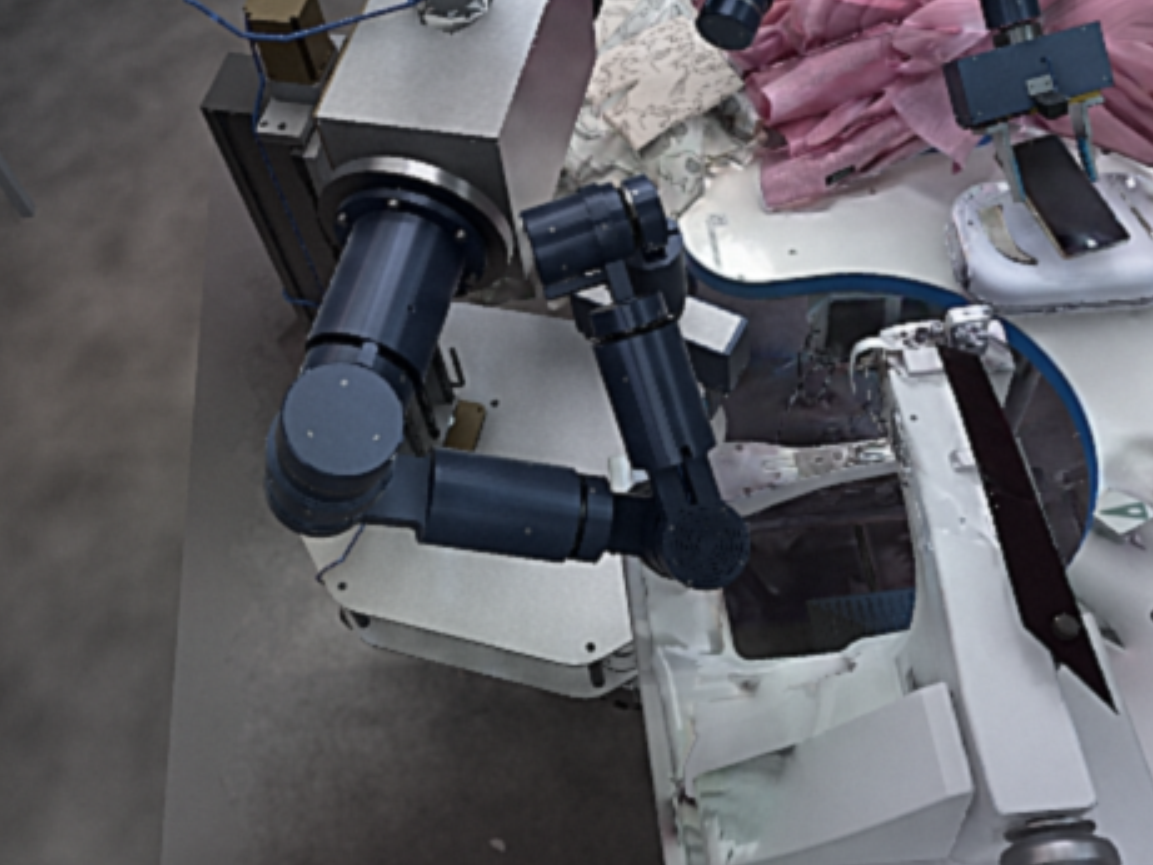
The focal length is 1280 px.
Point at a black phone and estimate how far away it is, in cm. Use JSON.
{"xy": [1071, 203], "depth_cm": 140.8}
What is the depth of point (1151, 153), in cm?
156.5
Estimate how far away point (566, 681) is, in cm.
184.4
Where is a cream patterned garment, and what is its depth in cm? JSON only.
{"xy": [669, 91], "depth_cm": 171.4}
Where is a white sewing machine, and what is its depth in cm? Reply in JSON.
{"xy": [786, 788], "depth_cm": 113.2}
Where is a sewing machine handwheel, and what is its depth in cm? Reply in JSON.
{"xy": [1046, 841], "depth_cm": 96.5}
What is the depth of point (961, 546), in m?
1.104
